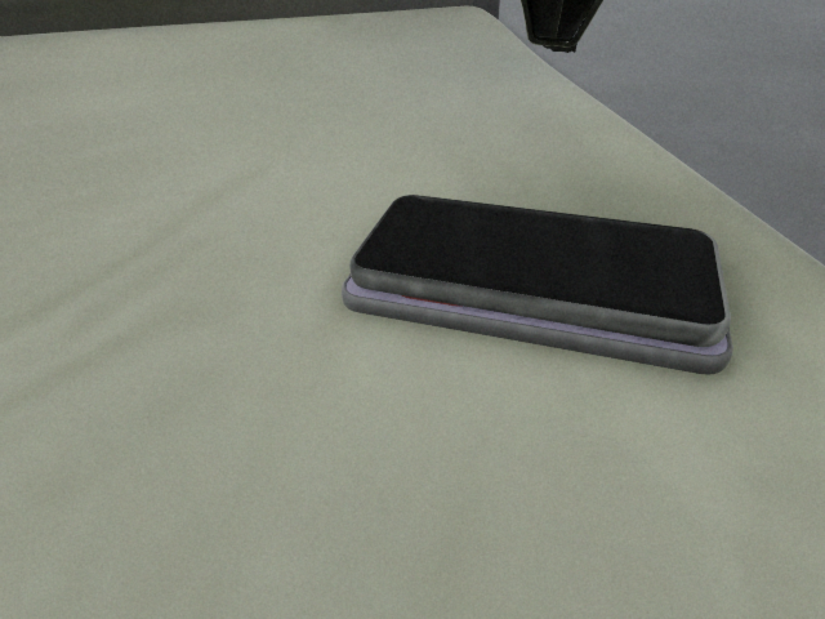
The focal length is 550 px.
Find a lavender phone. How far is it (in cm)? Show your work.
Position in the image: (547, 334)
Edge pixels: (341, 297), (731, 353)
Apparent span = √((731 − 341)² + (353 − 297)²) = 394 px
Physical span ≈ 15.7 cm
Depth = focal length × physical span ÷ apparent span = 550 × 15.7 ÷ 394 = 21.9 cm
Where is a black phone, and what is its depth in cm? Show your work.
Position in the image: (485, 250)
Edge pixels: (370, 231), (726, 293)
Apparent span = √((726 − 370)² + (293 − 231)²) = 361 px
Physical span ≈ 15.5 cm
Depth = focal length × physical span ÷ apparent span = 550 × 15.5 ÷ 361 = 23.6 cm
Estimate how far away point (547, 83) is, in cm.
50.6
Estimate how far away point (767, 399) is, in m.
0.201
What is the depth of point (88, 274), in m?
0.280
